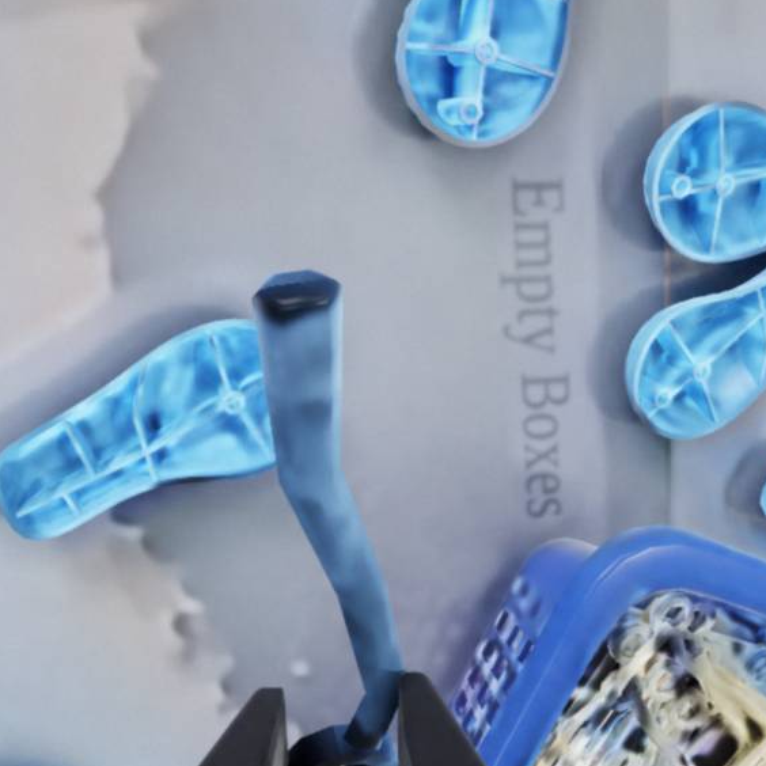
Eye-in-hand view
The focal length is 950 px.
The left-right offset of the light blue plastic cover at pixel [712, 169] with respect to the end effector is 0.087 meters to the right.
For the jaws to point directly at the light blue plastic cover at pixel [712, 169], the camera frame direction is up.
